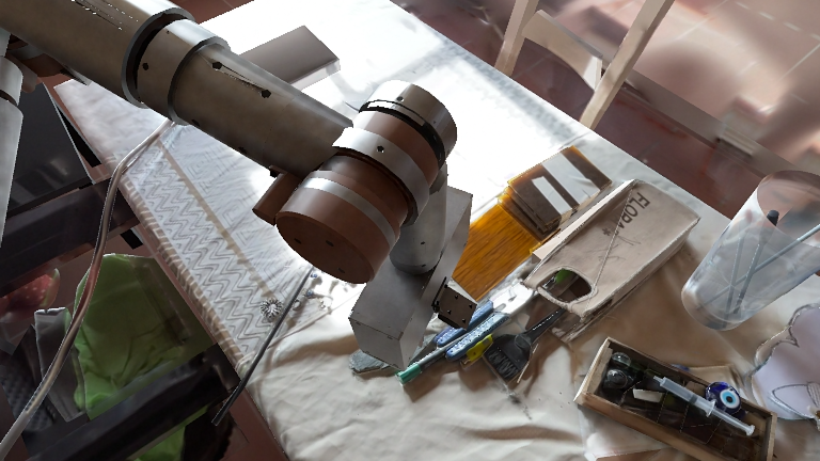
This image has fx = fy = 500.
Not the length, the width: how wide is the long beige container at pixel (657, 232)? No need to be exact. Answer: The span of the long beige container at pixel (657, 232) from edge to edge is 6 in.
